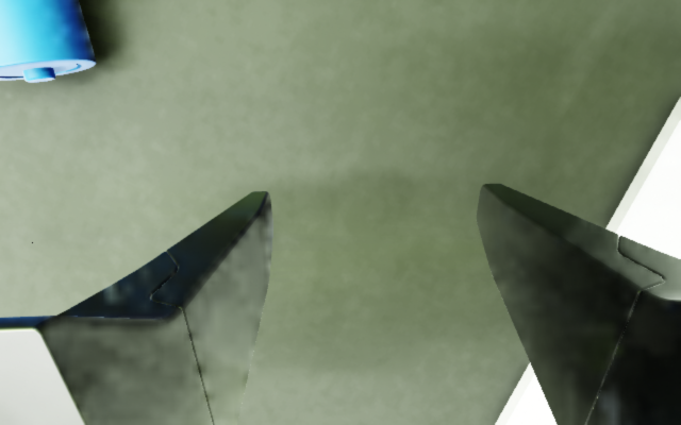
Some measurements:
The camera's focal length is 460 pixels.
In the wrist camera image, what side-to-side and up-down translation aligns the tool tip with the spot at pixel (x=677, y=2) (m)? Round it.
Just 0.11 m to the right and 0.04 m up.

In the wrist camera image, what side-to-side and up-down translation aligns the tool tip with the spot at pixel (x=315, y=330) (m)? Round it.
Just 0.02 m to the left and 0.08 m down.

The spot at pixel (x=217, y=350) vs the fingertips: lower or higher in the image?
In the image, the spot at pixel (x=217, y=350) appears lower than the fingertips.

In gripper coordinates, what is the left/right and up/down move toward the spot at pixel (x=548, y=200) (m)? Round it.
The alignment correction needed for the spot at pixel (x=548, y=200) in the gripper's own frame is 0.07 m to the right and 0.03 m down.

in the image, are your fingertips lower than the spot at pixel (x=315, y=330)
No.

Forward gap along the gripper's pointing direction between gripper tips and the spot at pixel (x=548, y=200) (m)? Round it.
Estimated 0.05 m.

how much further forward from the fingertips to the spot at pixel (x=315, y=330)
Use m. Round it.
Approximately 0.04 m.

